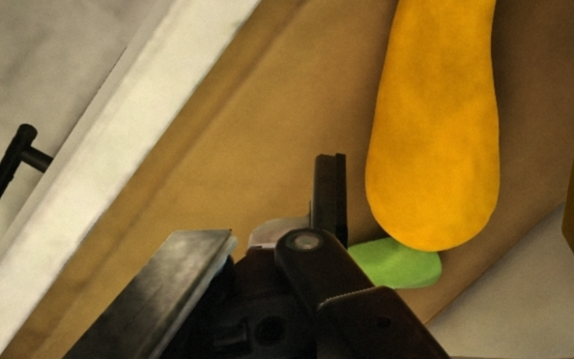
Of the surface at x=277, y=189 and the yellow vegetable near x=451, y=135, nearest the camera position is the yellow vegetable near x=451, y=135.
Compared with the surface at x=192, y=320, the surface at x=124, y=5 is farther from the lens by 0.607 meters.
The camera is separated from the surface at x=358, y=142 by 0.232 meters.
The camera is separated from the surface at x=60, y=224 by 0.161 meters.
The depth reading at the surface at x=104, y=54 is 0.746 meters.
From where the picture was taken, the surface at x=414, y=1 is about 0.182 meters away.
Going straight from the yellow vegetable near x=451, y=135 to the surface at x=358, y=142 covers 0.043 meters.
